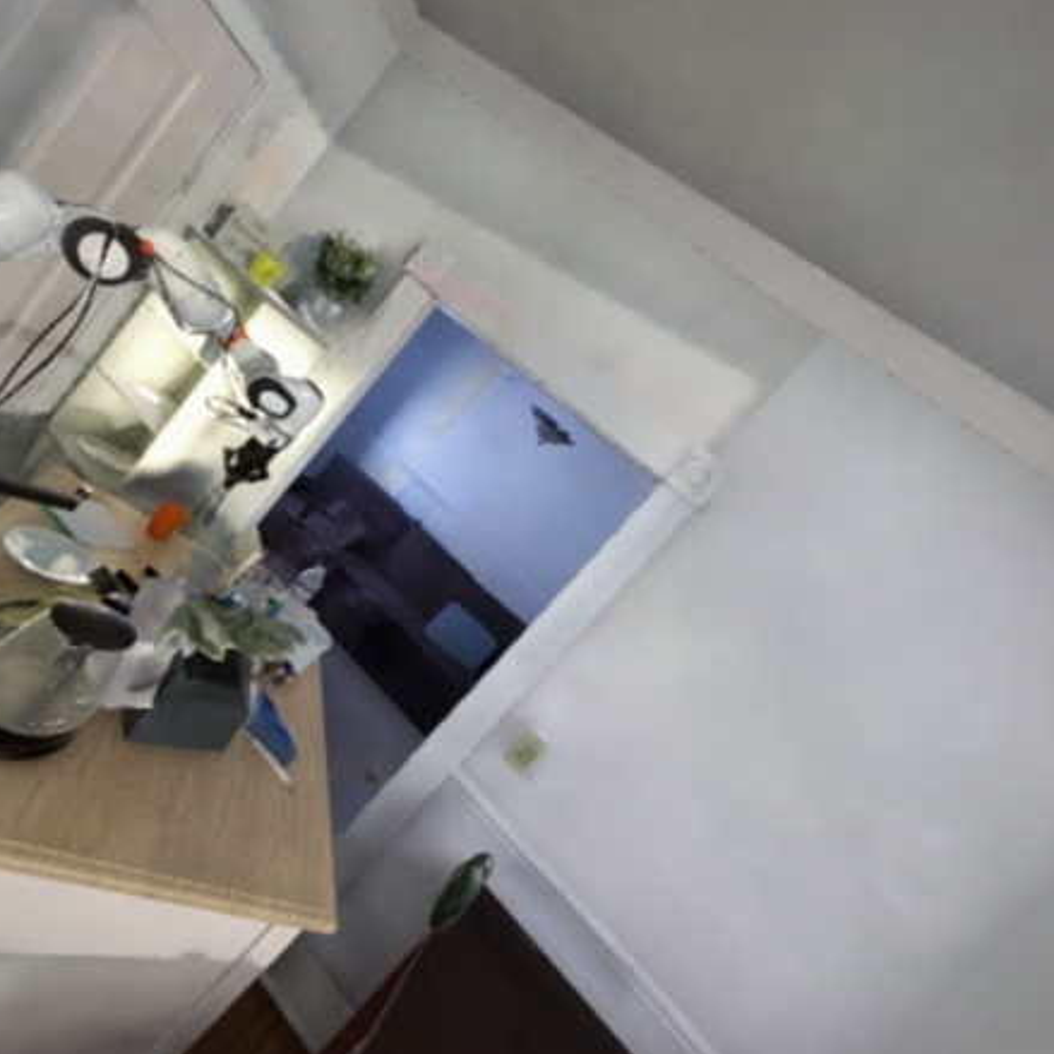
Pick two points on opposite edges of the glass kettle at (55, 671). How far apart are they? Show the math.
Actual span ≈ 14.9 cm
Edges: (15, 631), (94, 710)
Span in pixels = sqrt((94 - 15)^2 + (710 - 631)^2) = 112 px
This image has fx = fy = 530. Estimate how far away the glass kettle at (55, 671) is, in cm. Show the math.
Depth = focal length * actual span / span in pixels = 530 * 14.9 / 112 = 70.5 cm
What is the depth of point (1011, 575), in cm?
126.4
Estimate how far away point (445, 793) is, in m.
1.56
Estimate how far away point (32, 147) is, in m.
1.33
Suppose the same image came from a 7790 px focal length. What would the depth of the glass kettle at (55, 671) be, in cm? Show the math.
Depth = focal length * actual span / span in pixels = 7790 * 14.9 / 112 = 1036.3 cm
